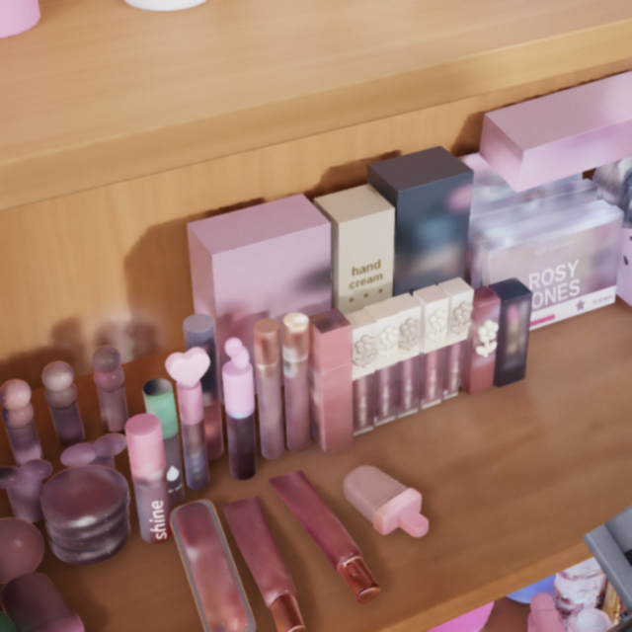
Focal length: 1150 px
From where the camera sits, does the long pink carton at pixel (593, 128) lie nearer than the gloss at pixel (141, 433)? Format: JSON -> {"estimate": false}
Measure the gloss at pixel (141, 433) to the long pink carton at pixel (593, 128), straight line. Report lengths in mm. Format: JSON -> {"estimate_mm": 424}
Give the 3D distance separating the spot at (274, 599) and the spot at (503, 183). Report lengths in mm. Format: JSON -> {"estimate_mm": 391}
Could you check which is nearer to the camera, the spot at (92, 503) or the spot at (503, 183)? Format: JSON -> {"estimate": "spot at (92, 503)"}
Compared with the spot at (153, 145), is the spot at (274, 599) farther from the camera? Format: JSON -> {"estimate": true}
Given the spot at (548, 583) and the spot at (537, 39), return the one farther from the camera. Format: JSON -> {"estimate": "spot at (548, 583)"}
